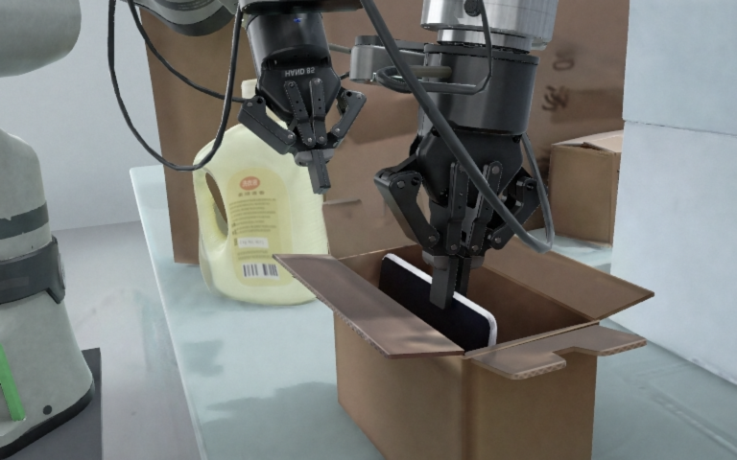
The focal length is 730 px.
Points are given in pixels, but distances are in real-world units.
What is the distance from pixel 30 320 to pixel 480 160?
393 mm

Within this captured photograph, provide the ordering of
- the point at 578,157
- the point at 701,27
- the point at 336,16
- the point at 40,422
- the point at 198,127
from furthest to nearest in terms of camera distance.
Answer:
the point at 578,157 > the point at 198,127 > the point at 336,16 > the point at 701,27 > the point at 40,422

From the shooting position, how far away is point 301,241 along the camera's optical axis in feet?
2.82

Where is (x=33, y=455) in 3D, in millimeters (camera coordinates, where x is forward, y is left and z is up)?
(587, 268, -181)

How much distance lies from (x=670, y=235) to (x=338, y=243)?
33.3 centimetres

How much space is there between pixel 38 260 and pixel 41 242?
0.055 feet

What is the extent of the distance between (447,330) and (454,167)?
0.12 metres

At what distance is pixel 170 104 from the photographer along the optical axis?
0.96 meters

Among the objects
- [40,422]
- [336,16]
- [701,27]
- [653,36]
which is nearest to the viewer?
[40,422]

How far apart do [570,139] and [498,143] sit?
69.1 centimetres

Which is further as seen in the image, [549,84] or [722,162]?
[549,84]

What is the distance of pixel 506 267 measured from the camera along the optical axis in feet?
1.87

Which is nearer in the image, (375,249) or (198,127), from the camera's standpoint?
(375,249)

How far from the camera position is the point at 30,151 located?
60.6 cm

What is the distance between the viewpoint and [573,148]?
1.08 m

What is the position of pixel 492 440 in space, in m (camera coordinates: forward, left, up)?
(0.453, -0.077, -0.130)

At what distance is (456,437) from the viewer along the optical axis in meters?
0.45

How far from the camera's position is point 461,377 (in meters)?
0.43

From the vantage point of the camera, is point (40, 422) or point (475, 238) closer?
point (475, 238)

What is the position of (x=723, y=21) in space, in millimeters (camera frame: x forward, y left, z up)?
(636, -307, 181)

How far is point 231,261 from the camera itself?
0.89 m

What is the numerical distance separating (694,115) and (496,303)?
27.7 cm

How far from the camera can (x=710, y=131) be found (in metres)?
0.67
